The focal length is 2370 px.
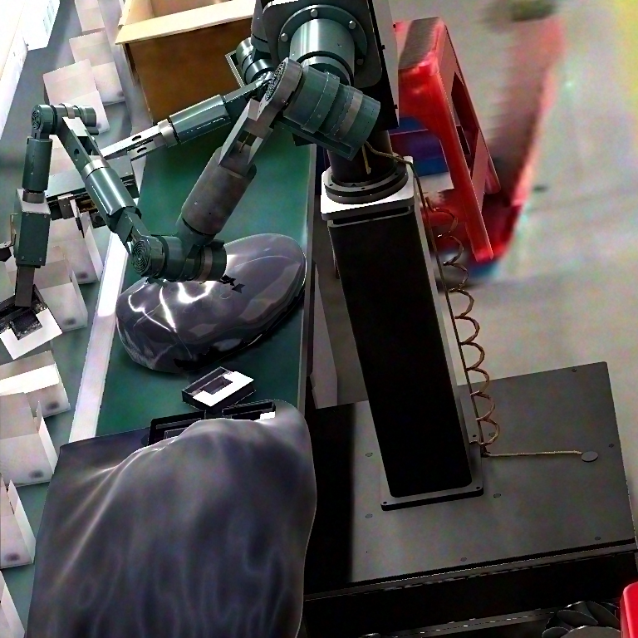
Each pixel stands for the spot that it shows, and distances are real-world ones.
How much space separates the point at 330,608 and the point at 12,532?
2.174 ft

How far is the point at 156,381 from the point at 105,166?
434 millimetres

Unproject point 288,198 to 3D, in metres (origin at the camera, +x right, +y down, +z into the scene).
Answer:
(-0.055, -0.217, 4.292)

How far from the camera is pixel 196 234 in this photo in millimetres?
3406

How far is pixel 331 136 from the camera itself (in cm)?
327.9

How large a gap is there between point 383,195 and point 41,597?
2.835ft

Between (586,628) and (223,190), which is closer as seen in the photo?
(223,190)

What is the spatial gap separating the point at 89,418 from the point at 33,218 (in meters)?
0.356

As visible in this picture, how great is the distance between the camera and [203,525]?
317.9 centimetres

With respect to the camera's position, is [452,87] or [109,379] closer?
[109,379]

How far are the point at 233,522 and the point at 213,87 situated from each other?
162.1 cm

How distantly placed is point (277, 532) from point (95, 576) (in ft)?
0.830

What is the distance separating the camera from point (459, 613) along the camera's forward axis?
386.8 centimetres

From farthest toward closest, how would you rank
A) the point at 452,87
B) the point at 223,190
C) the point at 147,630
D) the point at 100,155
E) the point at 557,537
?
the point at 452,87 → the point at 557,537 → the point at 100,155 → the point at 223,190 → the point at 147,630

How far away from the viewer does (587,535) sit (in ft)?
12.537

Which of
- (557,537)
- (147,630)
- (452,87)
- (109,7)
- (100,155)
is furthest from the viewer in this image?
(452,87)

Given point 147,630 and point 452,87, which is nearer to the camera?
point 147,630

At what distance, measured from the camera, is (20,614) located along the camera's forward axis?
334.7 centimetres

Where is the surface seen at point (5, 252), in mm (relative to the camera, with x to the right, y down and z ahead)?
(-487, -104, 3675)

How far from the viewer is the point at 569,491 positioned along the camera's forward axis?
3937 millimetres

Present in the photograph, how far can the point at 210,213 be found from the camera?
337.8 cm

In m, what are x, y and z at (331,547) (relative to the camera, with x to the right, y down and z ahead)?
(0.020, 0.379, 3.941)

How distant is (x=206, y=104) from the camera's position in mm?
4102
